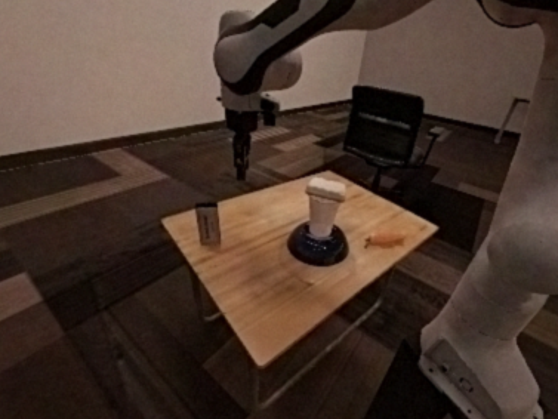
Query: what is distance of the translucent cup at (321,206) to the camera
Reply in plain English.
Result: In camera coordinates, the translucent cup at (321,206) has a depth of 0.694 m.
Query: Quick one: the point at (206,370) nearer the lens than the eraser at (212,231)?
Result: No.
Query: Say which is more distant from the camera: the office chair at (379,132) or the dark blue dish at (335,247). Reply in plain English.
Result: From the camera's viewpoint, the farther of the office chair at (379,132) and the dark blue dish at (335,247) is the office chair.
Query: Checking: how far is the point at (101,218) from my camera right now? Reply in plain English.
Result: The picture puts the point at (101,218) at a depth of 1.784 m.
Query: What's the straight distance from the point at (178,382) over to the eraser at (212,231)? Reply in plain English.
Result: A string stretched from the point at (178,382) to the eraser at (212,231) would measure 0.595 m.
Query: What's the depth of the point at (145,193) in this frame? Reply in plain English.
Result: The range from the camera to the point at (145,193) is 2.067 m.
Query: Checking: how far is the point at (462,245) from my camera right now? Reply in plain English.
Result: From where the picture was taken, the point at (462,245) is about 1.638 m away.
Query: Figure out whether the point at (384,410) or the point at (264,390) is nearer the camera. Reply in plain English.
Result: Of the point at (264,390) and the point at (384,410), the shallower in depth is the point at (384,410).
